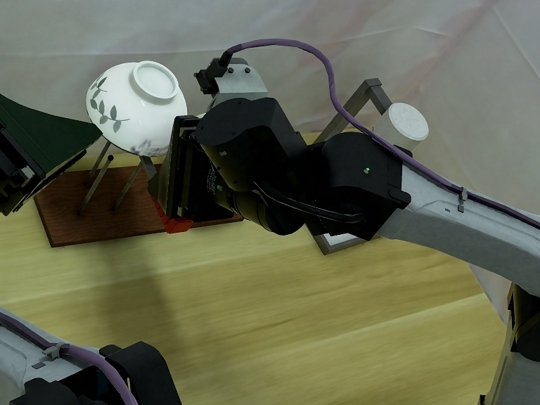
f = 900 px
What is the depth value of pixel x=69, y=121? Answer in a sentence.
Pixel x=69, y=121 is at a depth of 75.3 cm.
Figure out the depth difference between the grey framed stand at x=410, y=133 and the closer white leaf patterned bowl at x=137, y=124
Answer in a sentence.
Compared with the white leaf patterned bowl at x=137, y=124, the grey framed stand at x=410, y=133 is farther from the lens by 24.9 cm.
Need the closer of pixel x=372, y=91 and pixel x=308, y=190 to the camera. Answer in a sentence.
Between pixel x=372, y=91 and pixel x=308, y=190, the one closer to the camera is pixel x=308, y=190.
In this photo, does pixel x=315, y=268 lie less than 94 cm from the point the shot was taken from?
no
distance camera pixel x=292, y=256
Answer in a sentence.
From the viewpoint of this photo, pixel x=292, y=256 is 124.1 cm away.
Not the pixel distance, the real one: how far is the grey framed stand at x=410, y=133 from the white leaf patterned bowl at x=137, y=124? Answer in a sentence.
The real-world distance between the grey framed stand at x=410, y=133 and the white leaf patterned bowl at x=137, y=124 is approximately 40.9 cm.
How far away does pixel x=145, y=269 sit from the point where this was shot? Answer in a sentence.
The estimated depth of pixel x=145, y=269 from the camera is 111.2 cm.
